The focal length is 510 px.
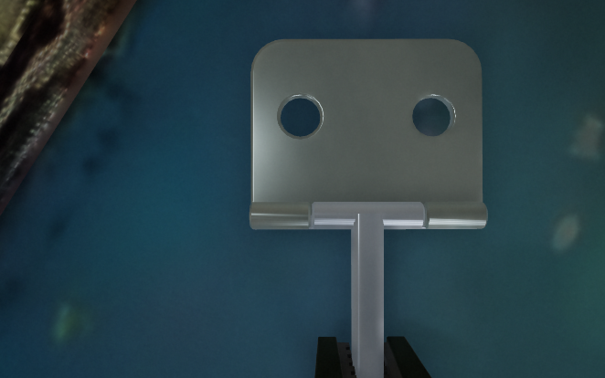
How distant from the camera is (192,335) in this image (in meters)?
0.150

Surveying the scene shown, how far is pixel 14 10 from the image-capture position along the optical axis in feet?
0.398

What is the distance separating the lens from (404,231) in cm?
15.1

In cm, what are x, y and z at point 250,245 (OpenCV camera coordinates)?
(-1.5, 1.7, 15.1)

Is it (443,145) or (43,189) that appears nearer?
(443,145)

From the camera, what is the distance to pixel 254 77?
0.121 meters

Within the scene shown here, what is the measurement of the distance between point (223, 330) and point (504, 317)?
8.4cm

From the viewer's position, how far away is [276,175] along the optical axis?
0.120m

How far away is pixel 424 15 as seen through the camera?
0.501 ft

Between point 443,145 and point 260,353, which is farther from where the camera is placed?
point 260,353

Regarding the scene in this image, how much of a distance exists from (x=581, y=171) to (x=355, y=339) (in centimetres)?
8.8

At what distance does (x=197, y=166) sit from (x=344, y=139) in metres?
0.052

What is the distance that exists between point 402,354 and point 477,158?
5.0 cm

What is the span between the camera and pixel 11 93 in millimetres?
131

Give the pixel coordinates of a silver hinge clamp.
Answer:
(290, 182)

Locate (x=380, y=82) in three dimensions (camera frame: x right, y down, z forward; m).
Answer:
(0.018, -0.025, 0.121)

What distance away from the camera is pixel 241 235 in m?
0.151
